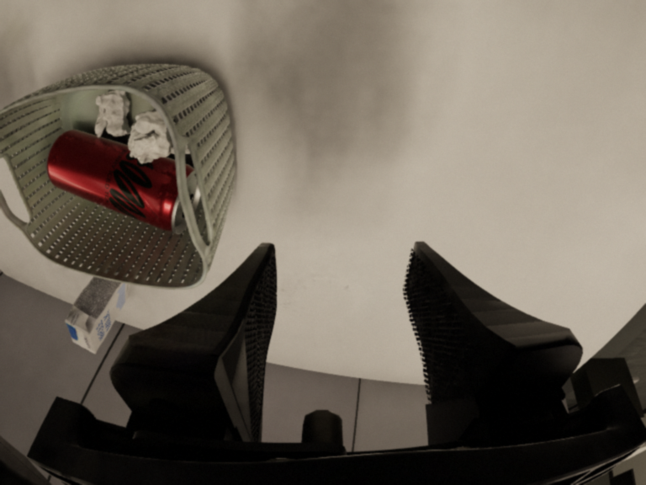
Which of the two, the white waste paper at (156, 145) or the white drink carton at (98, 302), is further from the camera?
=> The white drink carton is further away.
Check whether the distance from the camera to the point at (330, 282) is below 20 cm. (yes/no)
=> No
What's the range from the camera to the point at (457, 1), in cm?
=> Somewhere near 15.1 cm.
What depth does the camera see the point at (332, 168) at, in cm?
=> About 24.4 cm from the camera.
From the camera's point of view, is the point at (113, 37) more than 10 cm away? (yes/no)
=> Yes
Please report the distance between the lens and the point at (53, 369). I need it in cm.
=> Looks like 37.0 cm.
